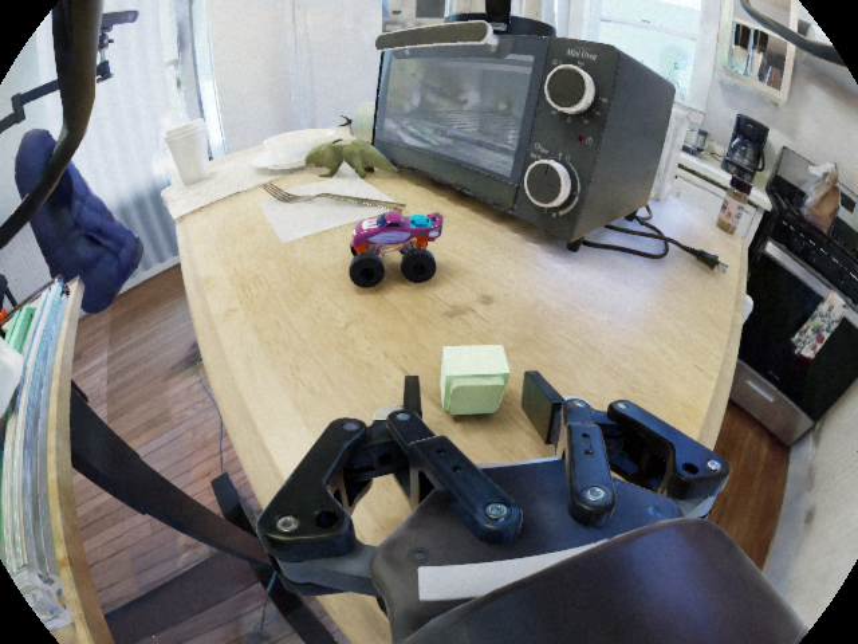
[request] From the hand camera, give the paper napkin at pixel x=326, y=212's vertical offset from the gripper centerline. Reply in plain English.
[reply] Just 108 millimetres up.
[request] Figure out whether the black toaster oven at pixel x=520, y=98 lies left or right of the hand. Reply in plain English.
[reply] Looks like right.
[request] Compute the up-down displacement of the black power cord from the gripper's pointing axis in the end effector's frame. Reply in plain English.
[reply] Shift 71 millimetres up to line up.
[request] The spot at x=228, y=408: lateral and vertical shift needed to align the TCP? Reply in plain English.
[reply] 143 millimetres left and 20 millimetres down, roughly.
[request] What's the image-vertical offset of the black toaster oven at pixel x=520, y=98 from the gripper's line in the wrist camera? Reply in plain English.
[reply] The black toaster oven at pixel x=520, y=98 is 215 millimetres up.
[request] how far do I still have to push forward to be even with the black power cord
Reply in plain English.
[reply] 136 millimetres.
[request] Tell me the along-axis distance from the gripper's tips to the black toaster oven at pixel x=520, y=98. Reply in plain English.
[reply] Approx. 146 millimetres.
